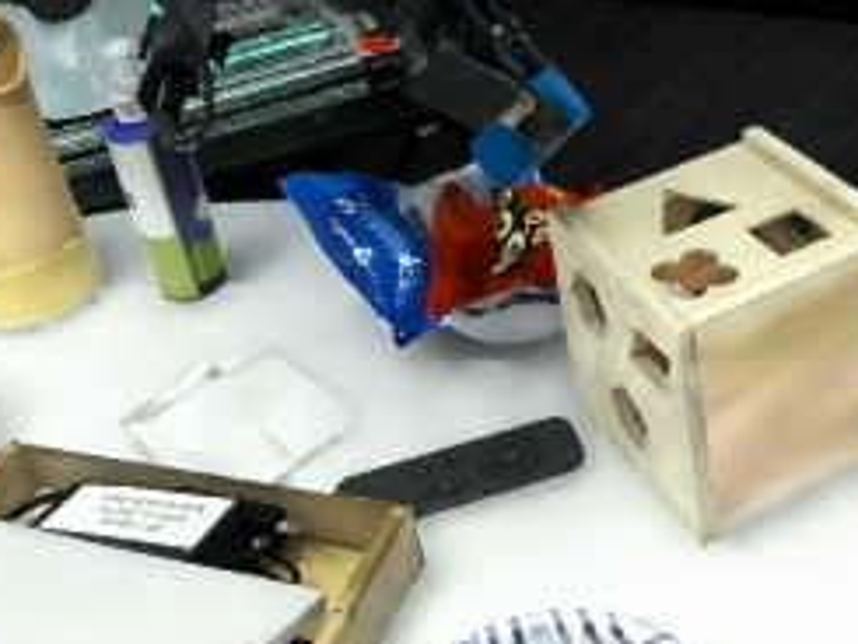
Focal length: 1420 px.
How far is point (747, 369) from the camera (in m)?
0.699
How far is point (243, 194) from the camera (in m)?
2.327
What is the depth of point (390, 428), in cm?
85.6
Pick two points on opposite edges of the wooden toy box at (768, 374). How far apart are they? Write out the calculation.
Real span ≈ 19.3 cm
Endpoints: (685, 164), (814, 489)
Span in the image = √((814 - 685)² + (489 - 164)²) = 350 px
